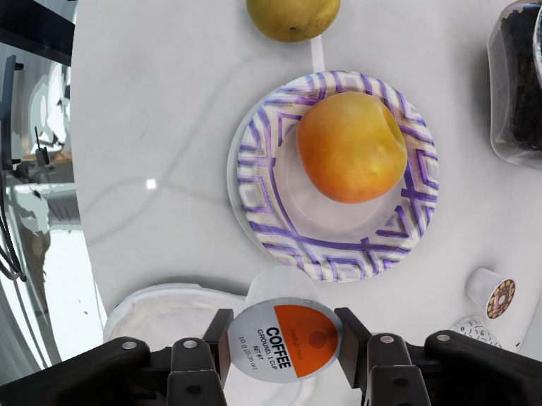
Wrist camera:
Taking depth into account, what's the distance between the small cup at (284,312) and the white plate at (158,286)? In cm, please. 15.3 cm
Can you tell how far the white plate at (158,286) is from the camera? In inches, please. 8.2 in
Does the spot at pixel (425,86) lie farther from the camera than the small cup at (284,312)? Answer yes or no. yes
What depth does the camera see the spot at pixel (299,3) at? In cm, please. 12.8 cm
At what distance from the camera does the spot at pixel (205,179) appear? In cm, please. 20.7 cm
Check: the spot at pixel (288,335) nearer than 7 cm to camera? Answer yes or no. no
